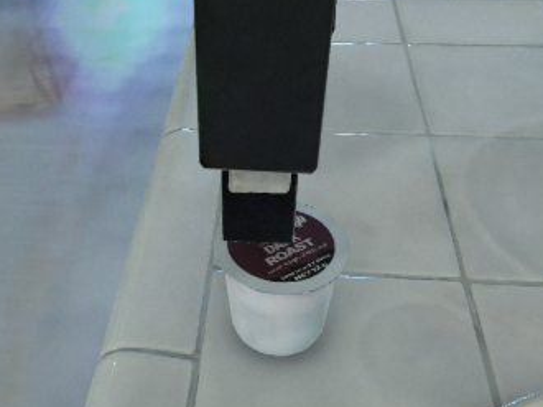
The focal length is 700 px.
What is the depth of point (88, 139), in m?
2.025
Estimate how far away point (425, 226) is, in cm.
33.3
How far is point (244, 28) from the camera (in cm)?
13.5
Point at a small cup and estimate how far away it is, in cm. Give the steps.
Pixel: (287, 315)
Edge pixels: (228, 295), (347, 264)
Span in the image = sqrt((347 - 228)^2 + (295 - 264)^2) = 123 px
Physical span: about 4.6 cm
Distance = focal length * physical span / span in the image = 700 * 4.6 / 123 = 26.2 cm
